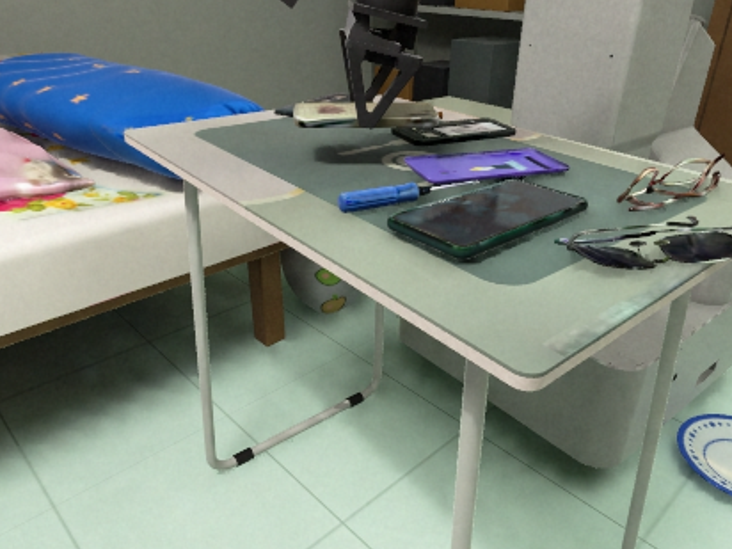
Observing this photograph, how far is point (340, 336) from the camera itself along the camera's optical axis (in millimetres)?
1297

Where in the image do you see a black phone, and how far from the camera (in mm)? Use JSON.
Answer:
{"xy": [462, 228], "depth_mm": 414}

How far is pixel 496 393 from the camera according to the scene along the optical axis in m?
1.001

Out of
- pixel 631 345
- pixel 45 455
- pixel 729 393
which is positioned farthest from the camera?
pixel 729 393

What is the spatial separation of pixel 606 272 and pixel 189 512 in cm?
74.5

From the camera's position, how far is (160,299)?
1.436 metres

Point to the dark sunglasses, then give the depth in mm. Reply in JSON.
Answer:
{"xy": [700, 249], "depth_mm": 407}

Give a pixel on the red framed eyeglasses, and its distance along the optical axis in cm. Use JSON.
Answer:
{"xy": [695, 169], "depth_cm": 53.1}

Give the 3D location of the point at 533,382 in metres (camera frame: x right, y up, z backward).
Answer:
(0.084, -0.054, -0.289)

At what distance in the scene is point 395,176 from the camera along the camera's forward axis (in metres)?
0.553

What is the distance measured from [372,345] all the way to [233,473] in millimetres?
427

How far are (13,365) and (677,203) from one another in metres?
1.233

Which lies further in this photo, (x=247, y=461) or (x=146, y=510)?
(x=247, y=461)

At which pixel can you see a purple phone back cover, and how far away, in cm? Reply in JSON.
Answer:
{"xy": [445, 162], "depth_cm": 58.4}

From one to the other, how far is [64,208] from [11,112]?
0.339m

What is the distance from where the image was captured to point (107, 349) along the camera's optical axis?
125.1 cm

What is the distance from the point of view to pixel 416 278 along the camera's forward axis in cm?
37.4

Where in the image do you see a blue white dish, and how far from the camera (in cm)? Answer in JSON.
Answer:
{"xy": [716, 448], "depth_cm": 99.2}

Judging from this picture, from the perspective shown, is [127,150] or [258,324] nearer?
[127,150]

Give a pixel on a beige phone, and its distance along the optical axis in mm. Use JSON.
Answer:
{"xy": [322, 112], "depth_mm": 565}

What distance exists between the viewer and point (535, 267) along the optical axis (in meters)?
0.388

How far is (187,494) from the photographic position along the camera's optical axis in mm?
909

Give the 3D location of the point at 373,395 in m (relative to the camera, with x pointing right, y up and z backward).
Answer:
(0.017, -0.233, -1.120)
